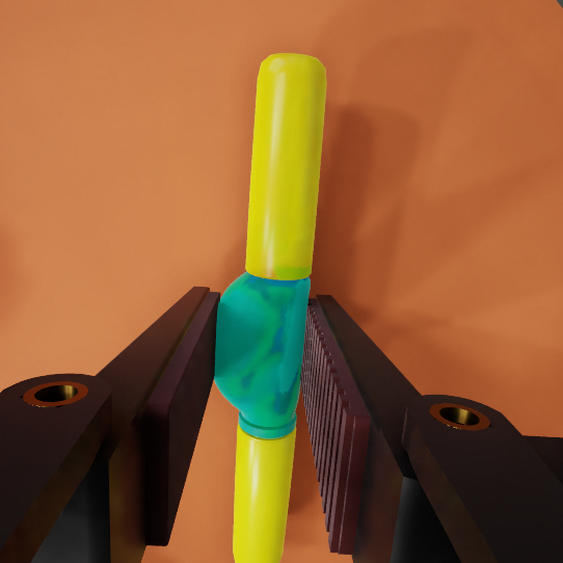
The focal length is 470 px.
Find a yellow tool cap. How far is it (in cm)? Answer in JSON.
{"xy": [257, 482], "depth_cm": 12.8}
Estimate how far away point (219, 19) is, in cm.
12.2
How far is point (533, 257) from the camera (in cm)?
13.9
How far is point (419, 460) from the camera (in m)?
0.044
